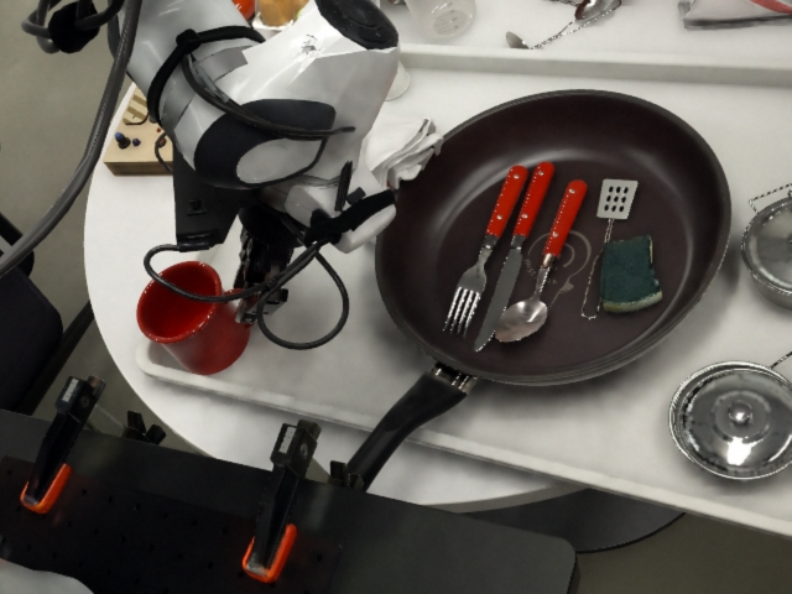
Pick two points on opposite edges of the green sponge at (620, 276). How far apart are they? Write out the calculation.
Physical size ≈ 4.5 cm
Opposite edges: (600, 280), (653, 270)
Size in the image = √((653 - 600)² + (280 - 270)²) = 54 px
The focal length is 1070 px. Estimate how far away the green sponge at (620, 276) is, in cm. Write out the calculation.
Depth = focal length · physical size / size in the image = 1070 · 4.5 / 54 = 89.2 cm
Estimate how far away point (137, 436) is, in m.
0.888
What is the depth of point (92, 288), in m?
1.198
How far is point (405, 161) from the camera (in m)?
1.009
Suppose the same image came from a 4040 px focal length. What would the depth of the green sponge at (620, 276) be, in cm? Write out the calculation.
Depth = focal length · physical size / size in the image = 4040 · 4.5 / 54 = 336.7 cm
